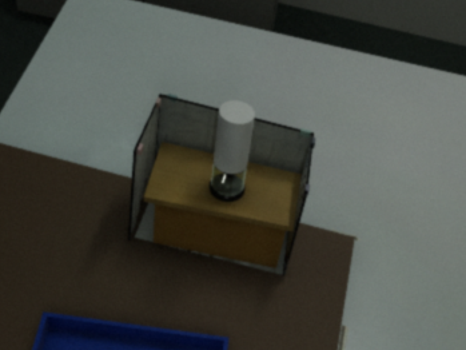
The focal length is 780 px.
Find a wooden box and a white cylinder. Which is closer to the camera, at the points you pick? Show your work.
Wooden box: at (179, 234), depth ~ 147.0 cm
White cylinder: at (234, 132), depth ~ 128.6 cm
Comparison: 128.6 < 147.0
Closer: white cylinder
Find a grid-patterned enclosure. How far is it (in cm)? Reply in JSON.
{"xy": [273, 201], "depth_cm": 143.3}
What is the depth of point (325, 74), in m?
1.89
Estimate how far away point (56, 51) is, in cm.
175.2
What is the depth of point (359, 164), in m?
1.73
